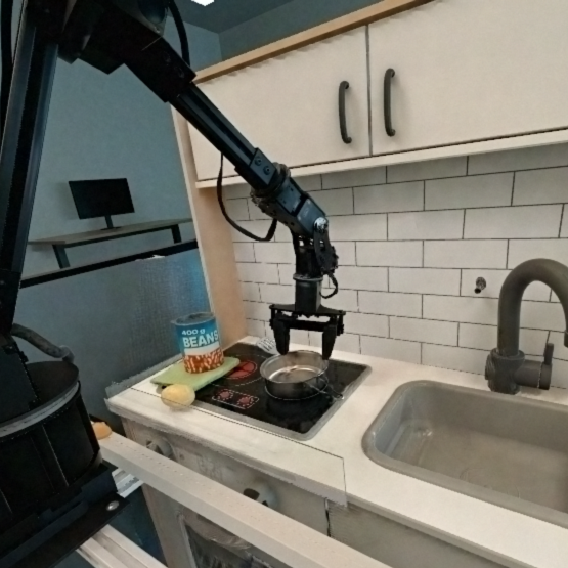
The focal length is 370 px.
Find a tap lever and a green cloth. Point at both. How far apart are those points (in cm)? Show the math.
Tap lever: pixel (545, 377), depth ≈ 43.1 cm
Green cloth: pixel (177, 369), depth ≈ 60.1 cm
Offset in the image plane ≈ 48.2 cm
Depth offset = 60.1 - 43.1 = 17.0 cm
Straight-line distance = √(offset in the image plane² + depth offset²) = √(48.2² + 17.0²) = 51.1 cm
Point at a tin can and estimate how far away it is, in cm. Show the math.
Pixel: (197, 348)
Opposite edges: (196, 324), (205, 371)
Size in the image = √((205 - 196)² + (371 - 324)²) = 48 px
Actual size ≈ 7.6 cm
Distance = focal length · actual size / size in the image = 370 · 7.6 / 48 = 58.6 cm
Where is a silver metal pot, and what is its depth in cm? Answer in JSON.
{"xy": [279, 373], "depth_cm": 56.7}
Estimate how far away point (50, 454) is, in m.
0.263
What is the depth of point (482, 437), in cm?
48.1
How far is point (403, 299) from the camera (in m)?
0.540
